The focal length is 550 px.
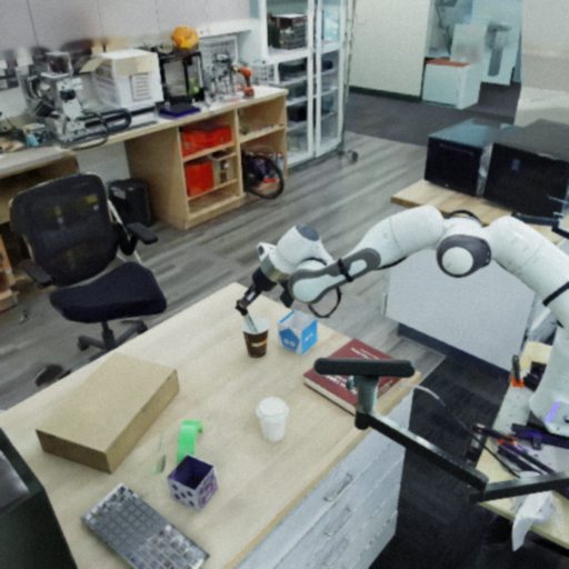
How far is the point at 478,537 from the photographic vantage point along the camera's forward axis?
2142 mm

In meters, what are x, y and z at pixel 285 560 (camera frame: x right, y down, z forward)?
(0.001, 0.692, 1.373)

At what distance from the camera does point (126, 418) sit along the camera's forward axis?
1.405 meters

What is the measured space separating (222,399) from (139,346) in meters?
0.390

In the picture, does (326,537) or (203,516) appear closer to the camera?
(203,516)

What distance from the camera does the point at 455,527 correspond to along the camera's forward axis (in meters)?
2.180

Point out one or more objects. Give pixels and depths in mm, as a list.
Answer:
- drawer (381,536): 1918 mm
- paper cup (260,342): 1693 mm
- brown cardboard box (87,427): 1379 mm

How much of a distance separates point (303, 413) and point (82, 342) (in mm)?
2029

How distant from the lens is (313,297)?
1421 millimetres

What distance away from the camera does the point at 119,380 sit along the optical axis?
4.994 ft

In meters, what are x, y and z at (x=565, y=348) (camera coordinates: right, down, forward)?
(0.680, 0.155, 1.329)

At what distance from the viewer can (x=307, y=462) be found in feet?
4.516

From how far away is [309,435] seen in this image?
4.771 feet

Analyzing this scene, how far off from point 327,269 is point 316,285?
51 mm

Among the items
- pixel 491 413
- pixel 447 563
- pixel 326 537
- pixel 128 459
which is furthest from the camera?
pixel 491 413

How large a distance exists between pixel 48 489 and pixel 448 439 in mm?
1839

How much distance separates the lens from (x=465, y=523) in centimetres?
219.2

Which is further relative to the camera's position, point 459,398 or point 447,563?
point 459,398
